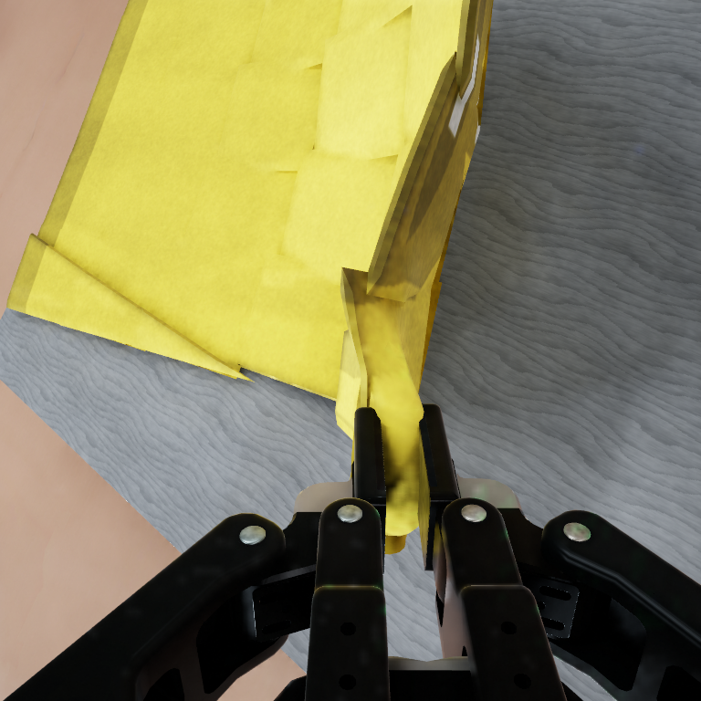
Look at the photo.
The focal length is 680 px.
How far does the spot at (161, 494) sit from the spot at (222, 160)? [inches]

8 in.

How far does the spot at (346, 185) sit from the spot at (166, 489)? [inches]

8 in.

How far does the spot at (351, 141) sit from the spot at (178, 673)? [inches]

11 in.

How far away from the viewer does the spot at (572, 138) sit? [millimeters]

306 mm.

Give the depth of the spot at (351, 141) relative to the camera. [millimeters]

343 mm.

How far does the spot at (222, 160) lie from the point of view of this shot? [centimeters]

42 cm.

